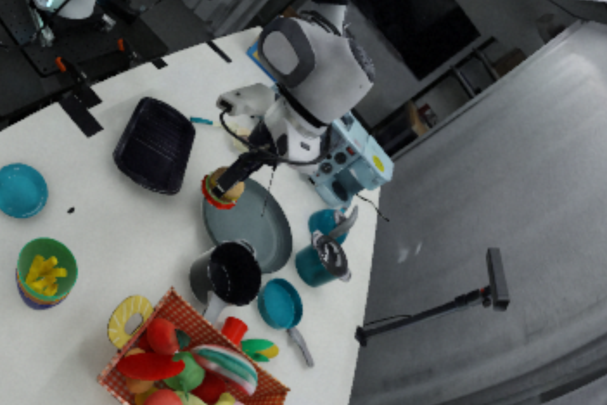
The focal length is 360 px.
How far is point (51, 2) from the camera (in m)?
0.595
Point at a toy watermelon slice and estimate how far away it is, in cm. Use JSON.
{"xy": [244, 379], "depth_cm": 45.9}
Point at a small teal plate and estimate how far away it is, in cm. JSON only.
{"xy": [14, 199], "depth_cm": 44.9}
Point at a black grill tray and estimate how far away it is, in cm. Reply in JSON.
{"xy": [146, 142], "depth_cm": 71.8}
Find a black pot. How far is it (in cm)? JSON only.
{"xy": [229, 272], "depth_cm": 68.0}
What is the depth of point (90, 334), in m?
0.438
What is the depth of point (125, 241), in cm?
56.9
